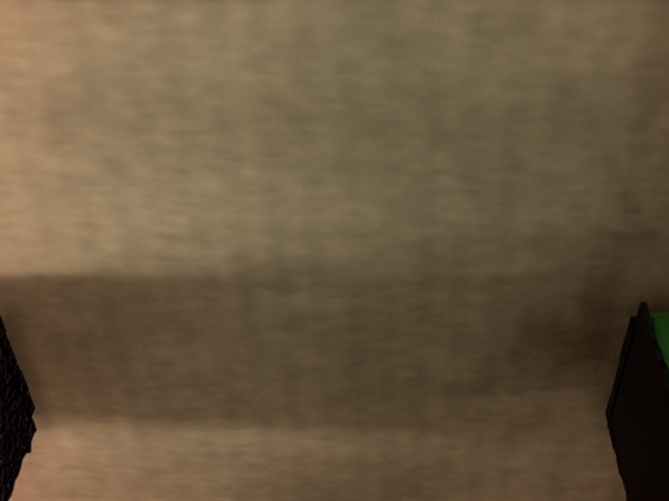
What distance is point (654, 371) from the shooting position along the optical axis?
0.106 metres

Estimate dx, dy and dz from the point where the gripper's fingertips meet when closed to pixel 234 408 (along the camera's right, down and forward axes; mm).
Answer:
(-14, 16, 8)

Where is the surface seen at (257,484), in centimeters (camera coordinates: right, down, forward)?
(-1.3, 4.1, 15.1)

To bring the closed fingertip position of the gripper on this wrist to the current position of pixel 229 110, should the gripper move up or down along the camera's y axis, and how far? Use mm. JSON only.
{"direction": "up", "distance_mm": 25}

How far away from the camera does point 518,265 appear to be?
0.118 metres

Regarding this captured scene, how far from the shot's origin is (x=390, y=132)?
10.5 centimetres

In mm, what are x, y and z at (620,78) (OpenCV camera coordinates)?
(33, -20, 99)

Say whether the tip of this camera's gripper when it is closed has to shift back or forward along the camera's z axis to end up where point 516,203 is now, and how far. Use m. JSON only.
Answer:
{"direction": "back", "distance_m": 0.019}

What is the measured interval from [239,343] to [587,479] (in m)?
0.065

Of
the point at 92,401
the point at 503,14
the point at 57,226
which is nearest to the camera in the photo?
the point at 503,14

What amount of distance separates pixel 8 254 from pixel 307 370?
46mm

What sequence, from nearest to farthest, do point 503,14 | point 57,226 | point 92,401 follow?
point 503,14 < point 57,226 < point 92,401

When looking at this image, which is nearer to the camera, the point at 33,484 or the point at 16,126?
the point at 16,126

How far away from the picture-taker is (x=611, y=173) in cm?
10.8

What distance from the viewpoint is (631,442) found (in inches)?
4.54

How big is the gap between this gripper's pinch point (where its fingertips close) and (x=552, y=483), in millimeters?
53

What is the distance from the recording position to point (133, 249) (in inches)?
4.66

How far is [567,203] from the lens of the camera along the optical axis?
0.111 m

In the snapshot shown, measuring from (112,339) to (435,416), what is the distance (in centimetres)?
5.1

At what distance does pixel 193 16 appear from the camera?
9.7 cm

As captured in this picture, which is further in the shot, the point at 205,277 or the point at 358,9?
the point at 205,277

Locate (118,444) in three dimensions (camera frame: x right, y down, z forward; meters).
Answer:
(-0.036, 0.032, 0.145)

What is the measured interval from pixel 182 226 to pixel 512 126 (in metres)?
0.045

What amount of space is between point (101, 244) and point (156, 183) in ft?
0.044

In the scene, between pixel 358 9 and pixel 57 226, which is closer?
pixel 358 9

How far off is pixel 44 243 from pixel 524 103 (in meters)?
0.066

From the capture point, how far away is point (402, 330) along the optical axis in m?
0.126
